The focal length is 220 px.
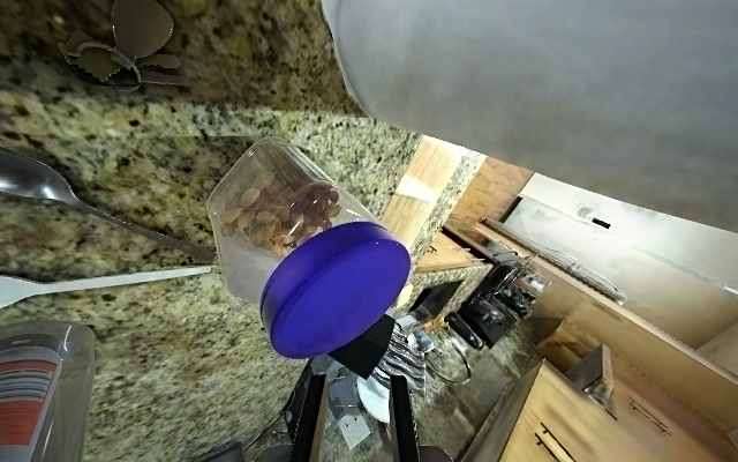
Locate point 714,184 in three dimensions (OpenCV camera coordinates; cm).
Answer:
(12.7, -1.7, 8.0)

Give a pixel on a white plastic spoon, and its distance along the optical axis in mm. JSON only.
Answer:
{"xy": [12, 287], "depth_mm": 175}

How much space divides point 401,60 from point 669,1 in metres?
0.123

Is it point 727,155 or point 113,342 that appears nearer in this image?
point 727,155

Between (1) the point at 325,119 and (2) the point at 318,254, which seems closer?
(2) the point at 318,254

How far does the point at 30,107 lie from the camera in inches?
5.44

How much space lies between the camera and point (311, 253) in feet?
0.403

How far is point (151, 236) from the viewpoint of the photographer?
0.204 m

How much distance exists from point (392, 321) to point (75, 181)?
610 millimetres

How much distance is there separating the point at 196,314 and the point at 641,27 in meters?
0.427

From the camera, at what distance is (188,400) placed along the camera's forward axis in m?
0.375

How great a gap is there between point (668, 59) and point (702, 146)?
0.032m

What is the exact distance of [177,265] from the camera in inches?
9.50

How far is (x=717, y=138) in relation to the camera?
0.234 feet

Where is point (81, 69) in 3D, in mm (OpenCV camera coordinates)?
(-186, -104, 141)

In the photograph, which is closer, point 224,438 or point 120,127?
point 120,127

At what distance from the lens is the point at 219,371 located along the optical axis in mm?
380

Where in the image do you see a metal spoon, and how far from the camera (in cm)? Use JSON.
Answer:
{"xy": [22, 183], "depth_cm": 15.0}

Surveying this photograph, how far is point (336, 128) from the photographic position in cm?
25.9
